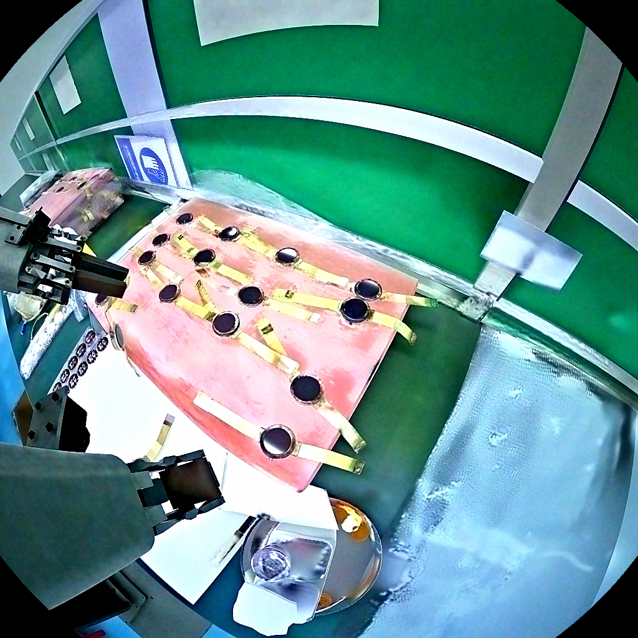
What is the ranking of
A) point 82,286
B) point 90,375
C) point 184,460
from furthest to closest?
point 90,375 → point 82,286 → point 184,460

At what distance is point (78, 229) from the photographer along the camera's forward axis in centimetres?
57.4

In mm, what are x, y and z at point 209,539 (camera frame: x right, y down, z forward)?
(-146, 293, 259)

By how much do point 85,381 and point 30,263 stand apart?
0.327 m

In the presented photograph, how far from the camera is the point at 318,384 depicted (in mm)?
302

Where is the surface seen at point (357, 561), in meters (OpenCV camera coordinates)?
(0.048, 0.304, 0.245)

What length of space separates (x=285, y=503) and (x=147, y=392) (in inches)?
10.87

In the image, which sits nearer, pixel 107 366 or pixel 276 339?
pixel 276 339

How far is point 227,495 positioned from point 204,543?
8.6 centimetres

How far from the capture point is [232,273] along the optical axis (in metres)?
0.404

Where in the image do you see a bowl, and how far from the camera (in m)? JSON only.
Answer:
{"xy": [357, 552], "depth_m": 0.252}

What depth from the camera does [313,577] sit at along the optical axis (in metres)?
0.185

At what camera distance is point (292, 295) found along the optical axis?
0.377 metres

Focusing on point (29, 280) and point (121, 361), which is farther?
point (121, 361)

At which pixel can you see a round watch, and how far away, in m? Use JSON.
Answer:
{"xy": [231, 323], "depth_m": 0.348}

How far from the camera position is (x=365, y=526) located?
26.7cm

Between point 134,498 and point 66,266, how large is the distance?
0.252 meters

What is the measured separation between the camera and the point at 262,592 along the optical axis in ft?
0.478

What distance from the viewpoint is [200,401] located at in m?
0.298
